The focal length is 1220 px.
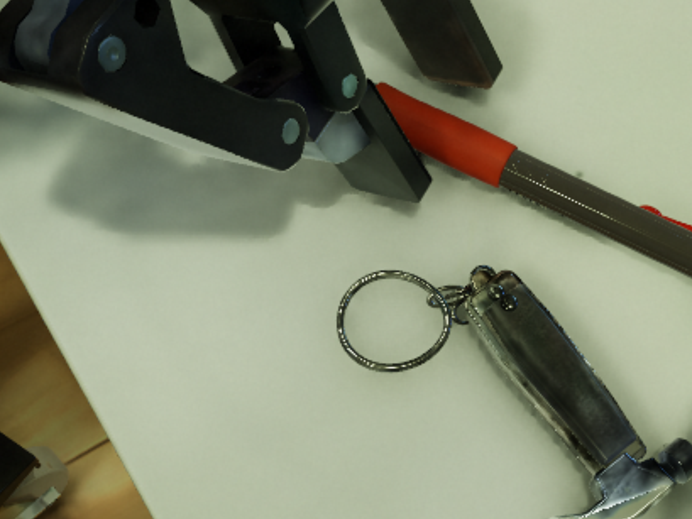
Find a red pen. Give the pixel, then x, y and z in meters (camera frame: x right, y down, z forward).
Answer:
(476, 159), at (0.032, -0.024, 0.296)

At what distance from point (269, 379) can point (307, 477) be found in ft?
0.082

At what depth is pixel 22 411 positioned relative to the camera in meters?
1.065

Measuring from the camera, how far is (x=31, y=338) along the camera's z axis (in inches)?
42.98

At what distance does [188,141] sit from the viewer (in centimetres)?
23.6

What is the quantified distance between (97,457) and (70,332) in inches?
30.57

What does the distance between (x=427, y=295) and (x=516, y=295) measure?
26 millimetres

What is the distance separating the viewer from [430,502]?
27.2 cm

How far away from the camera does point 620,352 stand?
0.284 metres

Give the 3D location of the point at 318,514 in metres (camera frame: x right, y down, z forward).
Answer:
(-0.006, 0.056, 0.273)

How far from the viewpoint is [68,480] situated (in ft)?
3.403

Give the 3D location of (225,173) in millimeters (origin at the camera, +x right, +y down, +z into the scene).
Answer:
(-29, -22, 310)

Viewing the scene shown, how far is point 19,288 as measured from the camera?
1.112 m

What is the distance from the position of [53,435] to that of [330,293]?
31.78 inches

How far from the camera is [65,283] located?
300 mm
